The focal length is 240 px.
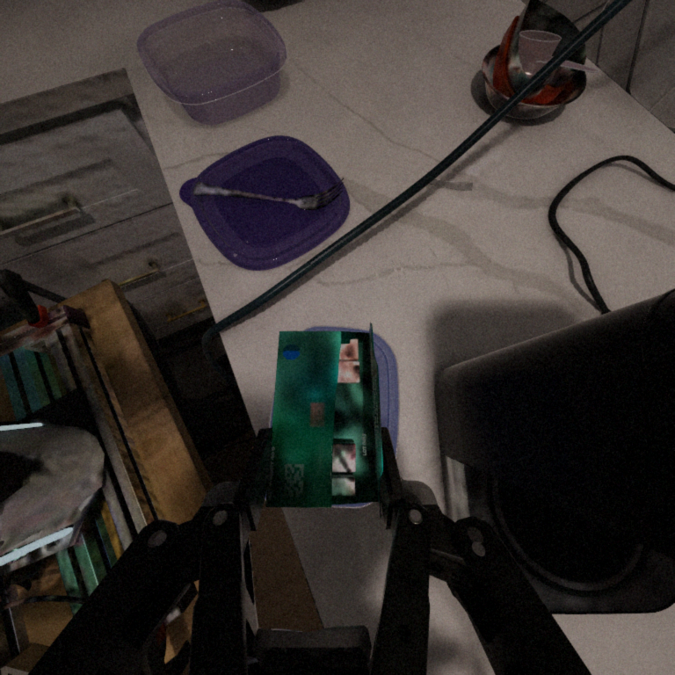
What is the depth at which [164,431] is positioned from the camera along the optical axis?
1.337 feet

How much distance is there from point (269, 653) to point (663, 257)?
0.473 metres

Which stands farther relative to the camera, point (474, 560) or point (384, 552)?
point (384, 552)

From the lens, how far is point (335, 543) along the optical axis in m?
0.204

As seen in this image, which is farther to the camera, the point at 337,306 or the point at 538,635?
the point at 337,306

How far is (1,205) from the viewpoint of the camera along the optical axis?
18.07 inches

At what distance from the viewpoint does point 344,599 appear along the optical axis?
0.637 feet

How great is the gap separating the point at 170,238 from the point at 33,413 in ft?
1.609

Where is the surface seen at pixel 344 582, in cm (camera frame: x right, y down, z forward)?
(0.6, 19.7, 19.7)

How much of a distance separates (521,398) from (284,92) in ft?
1.566

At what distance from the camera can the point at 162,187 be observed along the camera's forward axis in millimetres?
549

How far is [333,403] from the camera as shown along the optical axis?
131 mm

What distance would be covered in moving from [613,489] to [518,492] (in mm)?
114

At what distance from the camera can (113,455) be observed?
0.364 m

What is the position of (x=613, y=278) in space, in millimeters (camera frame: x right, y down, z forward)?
(304, -65, 269)

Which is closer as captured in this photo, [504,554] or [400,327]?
[504,554]

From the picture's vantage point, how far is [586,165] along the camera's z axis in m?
0.312
